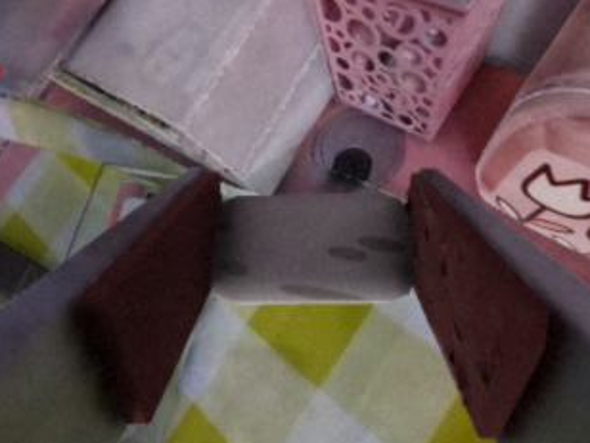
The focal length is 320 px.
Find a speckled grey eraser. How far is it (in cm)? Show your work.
Location: (355, 229)
Endpoints: (214, 250), (409, 247)
Size in the image = √((409 - 214)² + (250 - 247)²) = 195 px
Actual size ≈ 4.0 cm
Depth = focal length × actual size / size in the image = 320 × 4.0 / 195 = 6.6 cm
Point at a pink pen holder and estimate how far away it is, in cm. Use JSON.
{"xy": [424, 50], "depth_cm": 12.9}
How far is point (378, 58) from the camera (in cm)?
15.0
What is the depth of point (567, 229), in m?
0.130
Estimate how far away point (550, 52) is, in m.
0.108
